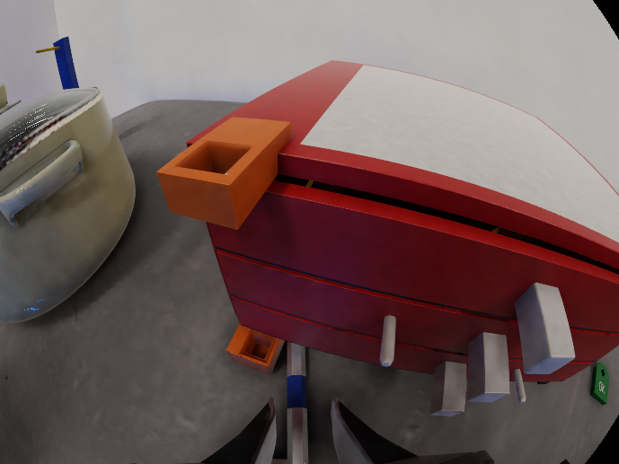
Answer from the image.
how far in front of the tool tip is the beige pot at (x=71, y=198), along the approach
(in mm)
29 mm

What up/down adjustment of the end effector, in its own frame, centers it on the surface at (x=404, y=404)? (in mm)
18 mm down

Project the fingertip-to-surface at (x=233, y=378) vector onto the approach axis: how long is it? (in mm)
31 mm

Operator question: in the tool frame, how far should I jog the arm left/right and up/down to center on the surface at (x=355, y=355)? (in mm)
28 mm to the right; 24 mm up

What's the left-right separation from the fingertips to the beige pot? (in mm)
162 mm to the left

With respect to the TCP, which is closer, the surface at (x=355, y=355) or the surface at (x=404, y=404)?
The surface at (x=355, y=355)

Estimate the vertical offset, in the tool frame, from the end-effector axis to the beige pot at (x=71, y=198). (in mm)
112 mm up

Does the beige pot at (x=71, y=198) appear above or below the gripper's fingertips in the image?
Above

